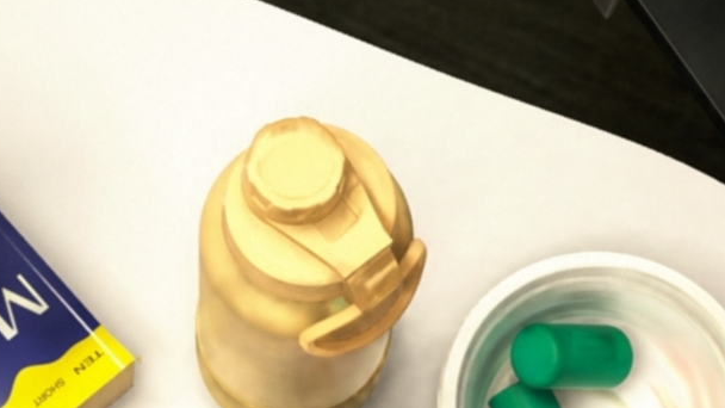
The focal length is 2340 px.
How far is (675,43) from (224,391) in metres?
0.306

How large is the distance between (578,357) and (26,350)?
0.262 meters

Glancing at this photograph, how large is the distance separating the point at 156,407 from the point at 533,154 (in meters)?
0.233

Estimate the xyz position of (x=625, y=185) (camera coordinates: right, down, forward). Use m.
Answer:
(0.135, -0.009, 1.200)

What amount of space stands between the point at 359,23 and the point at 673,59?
0.851 meters

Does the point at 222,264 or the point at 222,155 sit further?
the point at 222,155

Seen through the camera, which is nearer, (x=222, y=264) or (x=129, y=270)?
(x=222, y=264)

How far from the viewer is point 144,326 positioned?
1161 mm

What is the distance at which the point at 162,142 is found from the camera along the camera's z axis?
46.88 inches

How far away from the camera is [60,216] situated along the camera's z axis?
3.856 ft

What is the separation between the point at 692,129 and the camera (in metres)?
2.044

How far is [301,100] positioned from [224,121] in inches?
1.60

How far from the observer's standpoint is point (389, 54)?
121.4 centimetres

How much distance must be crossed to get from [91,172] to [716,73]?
0.326 meters

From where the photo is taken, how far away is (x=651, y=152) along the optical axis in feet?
3.958

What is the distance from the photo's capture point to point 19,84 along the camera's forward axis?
119.5 cm

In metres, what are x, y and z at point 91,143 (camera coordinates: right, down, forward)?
(-0.138, -0.031, 1.188)

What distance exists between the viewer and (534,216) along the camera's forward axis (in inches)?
46.92

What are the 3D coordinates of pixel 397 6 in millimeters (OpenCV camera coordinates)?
(31, -174, 2061)

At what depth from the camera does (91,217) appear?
46.31 inches
